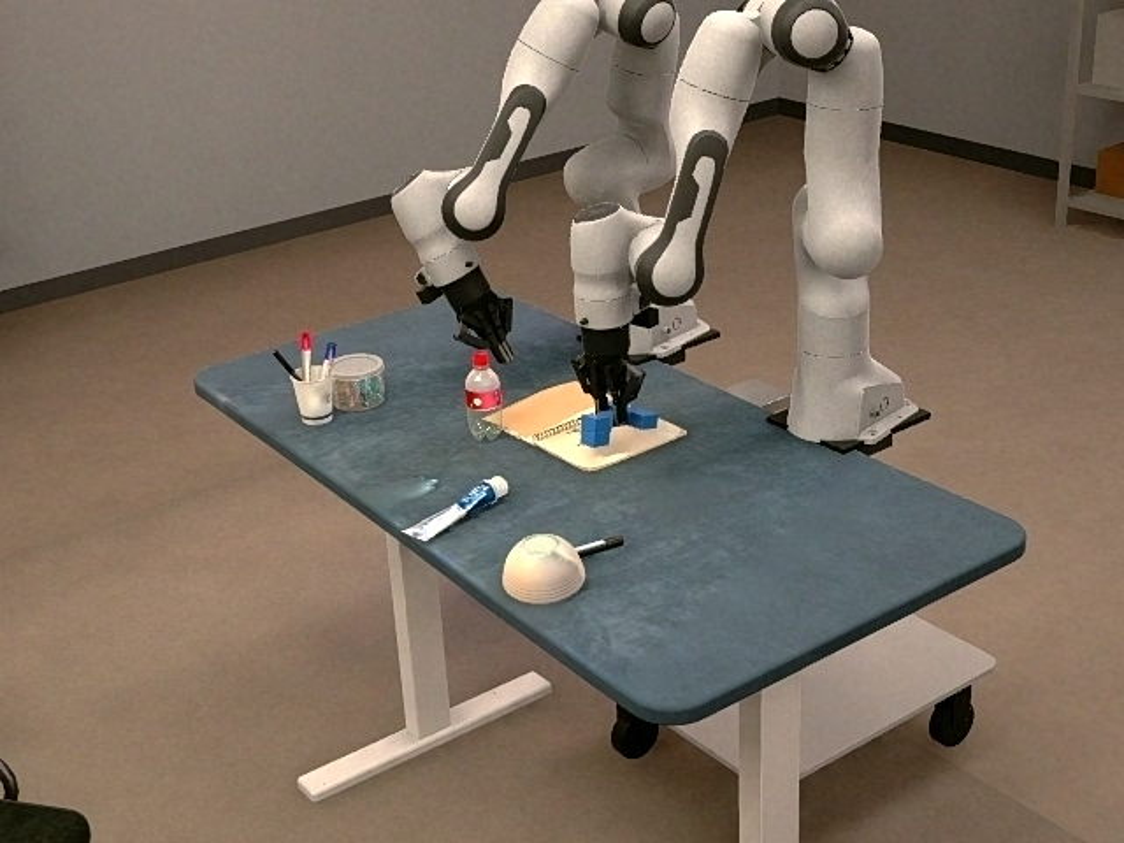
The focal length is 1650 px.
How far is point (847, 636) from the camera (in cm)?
210.9
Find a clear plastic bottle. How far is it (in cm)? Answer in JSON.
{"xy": [482, 404], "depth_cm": 263.8}
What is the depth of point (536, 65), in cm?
258.2
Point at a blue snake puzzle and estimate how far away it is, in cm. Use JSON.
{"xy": [599, 432], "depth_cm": 255.6}
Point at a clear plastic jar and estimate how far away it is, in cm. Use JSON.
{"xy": [359, 390], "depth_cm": 279.2}
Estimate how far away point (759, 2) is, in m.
2.373
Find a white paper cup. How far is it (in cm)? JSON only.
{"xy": [317, 390], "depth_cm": 273.3}
